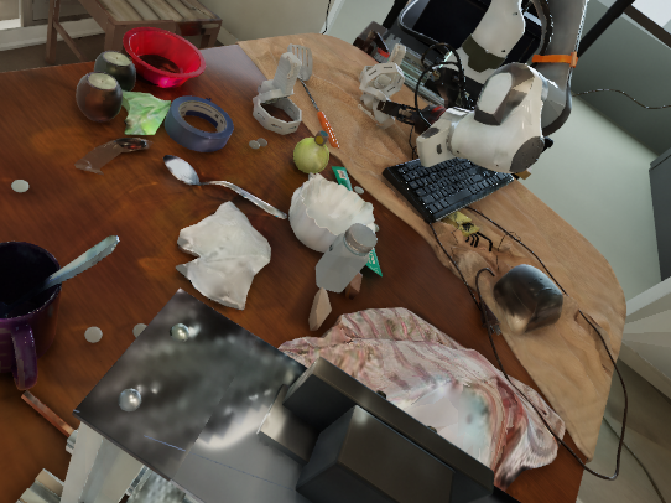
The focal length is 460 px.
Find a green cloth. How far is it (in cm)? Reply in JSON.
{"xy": [139, 105], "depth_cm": 73.8}
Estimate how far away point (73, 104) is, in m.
0.71
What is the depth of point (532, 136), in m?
0.74
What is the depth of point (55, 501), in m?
0.38
